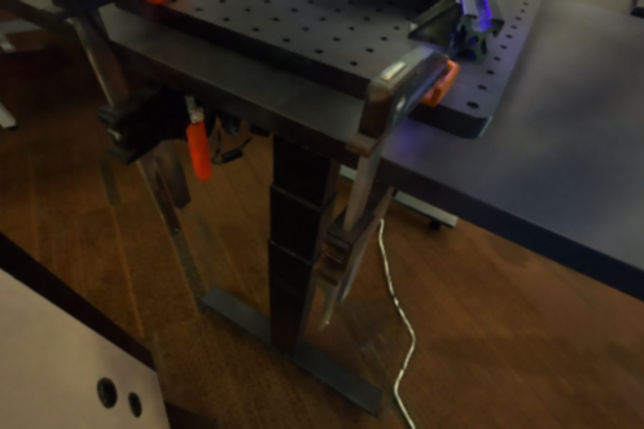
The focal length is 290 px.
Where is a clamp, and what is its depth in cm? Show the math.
Pixel: (426, 68)
Endpoints: (315, 274), (429, 47)
Size in the image = √((429 - 315)² + (274 - 47)²) = 254 px
Physical size ≈ 13.6 cm
Distance = focal length · physical size / size in the image = 290 · 13.6 / 254 = 15.5 cm
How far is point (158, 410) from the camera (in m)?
0.299
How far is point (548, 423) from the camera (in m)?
0.857
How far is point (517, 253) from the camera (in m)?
1.196
